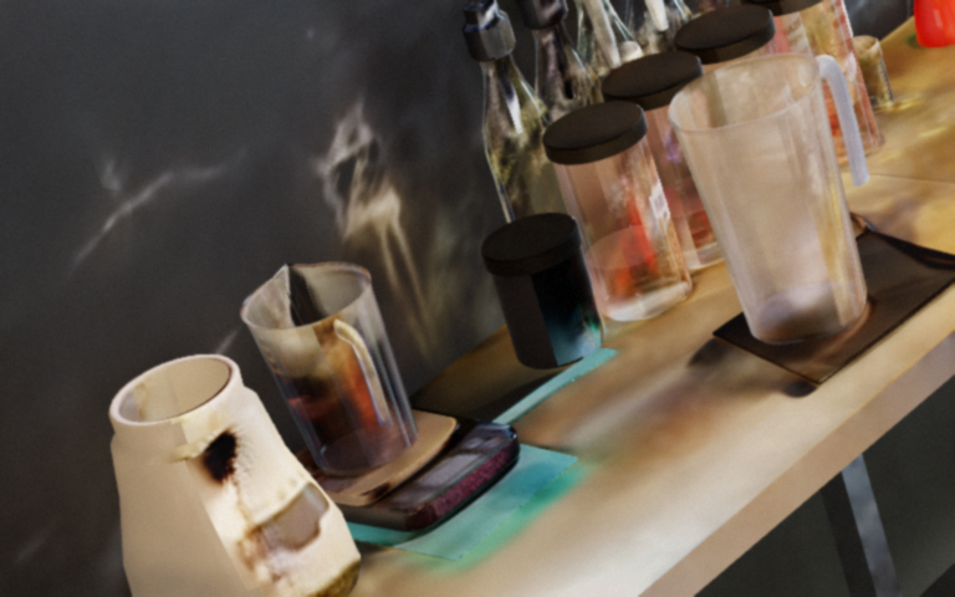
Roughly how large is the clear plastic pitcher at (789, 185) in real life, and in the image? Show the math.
Physical span ≈ 24.8 cm
Opposite edges: (741, 61), (846, 329)
Span in the image = sqrt((846 - 741)^2 + (329 - 61)^2) = 288 px
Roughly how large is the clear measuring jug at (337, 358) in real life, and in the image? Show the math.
Physical span ≈ 19.5 cm
Opposite edges: (289, 263), (391, 462)
Span in the image = sqrt((391 - 289)^2 + (462 - 263)^2) = 224 px
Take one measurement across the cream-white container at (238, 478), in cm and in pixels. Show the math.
Physical span ≈ 15.4 cm
Opposite edges: (118, 492), (307, 471)
Span in the image = sqrt((307 - 118)^2 + (492 - 471)^2) = 190 px
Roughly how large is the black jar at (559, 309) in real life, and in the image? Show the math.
Physical span ≈ 8.3 cm
Opposite edges: (507, 326), (596, 298)
Span in the image = sqrt((596 - 507)^2 + (326 - 298)^2) = 93 px
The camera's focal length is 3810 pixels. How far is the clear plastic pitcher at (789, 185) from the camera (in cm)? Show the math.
Distance from the camera = focal length * physical span / span in the image = 3810 * 24.8 / 288 = 328.1 cm
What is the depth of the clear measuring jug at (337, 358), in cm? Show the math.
Distance from the camera = focal length * physical span / span in the image = 3810 * 19.5 / 224 = 331.7 cm
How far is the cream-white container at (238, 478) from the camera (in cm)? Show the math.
Distance from the camera = focal length * physical span / span in the image = 3810 * 15.4 / 190 = 308.8 cm
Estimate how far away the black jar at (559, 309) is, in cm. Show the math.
Distance from the camera = focal length * physical span / span in the image = 3810 * 8.3 / 93 = 340.0 cm
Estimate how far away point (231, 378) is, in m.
3.077
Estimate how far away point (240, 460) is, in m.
3.059
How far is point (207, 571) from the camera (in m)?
3.058
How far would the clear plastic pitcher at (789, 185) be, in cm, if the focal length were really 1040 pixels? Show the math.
Distance from the camera = focal length * physical span / span in the image = 1040 * 24.8 / 288 = 89.6 cm
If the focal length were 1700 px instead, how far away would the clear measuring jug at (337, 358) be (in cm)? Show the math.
Distance from the camera = focal length * physical span / span in the image = 1700 * 19.5 / 224 = 148.0 cm
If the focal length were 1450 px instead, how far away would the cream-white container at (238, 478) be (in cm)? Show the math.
Distance from the camera = focal length * physical span / span in the image = 1450 * 15.4 / 190 = 117.5 cm
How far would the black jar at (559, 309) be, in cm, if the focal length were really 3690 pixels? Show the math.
Distance from the camera = focal length * physical span / span in the image = 3690 * 8.3 / 93 = 329.3 cm
